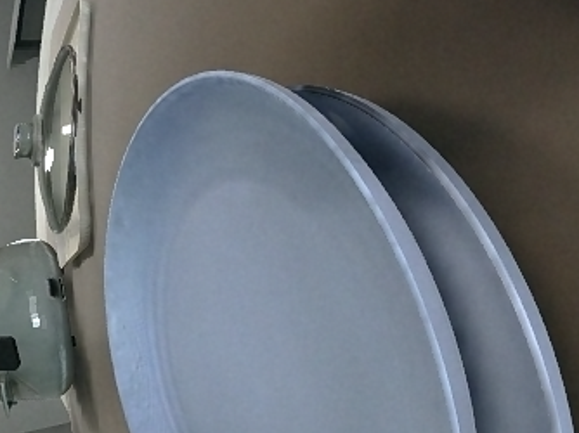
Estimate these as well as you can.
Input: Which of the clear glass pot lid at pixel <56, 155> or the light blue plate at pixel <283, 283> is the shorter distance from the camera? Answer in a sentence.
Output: Checking the clear glass pot lid at pixel <56, 155> against the light blue plate at pixel <283, 283>, the one with less depth is the light blue plate.
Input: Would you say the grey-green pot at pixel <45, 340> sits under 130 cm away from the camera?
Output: yes
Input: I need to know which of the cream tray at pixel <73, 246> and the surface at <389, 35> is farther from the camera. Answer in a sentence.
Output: Measured from the camera, the farther of the cream tray at pixel <73, 246> and the surface at <389, 35> is the cream tray at pixel <73, 246>.
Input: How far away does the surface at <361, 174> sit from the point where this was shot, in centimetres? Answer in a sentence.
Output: The distance from the camera to the surface at <361, 174> is 11.4 cm.
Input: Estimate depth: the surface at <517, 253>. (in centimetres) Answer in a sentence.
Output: From where the picture was taken, the surface at <517, 253> is about 12.4 cm away.
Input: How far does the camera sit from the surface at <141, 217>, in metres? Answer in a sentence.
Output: The surface at <141, 217> lies at roughly 0.248 m from the camera.
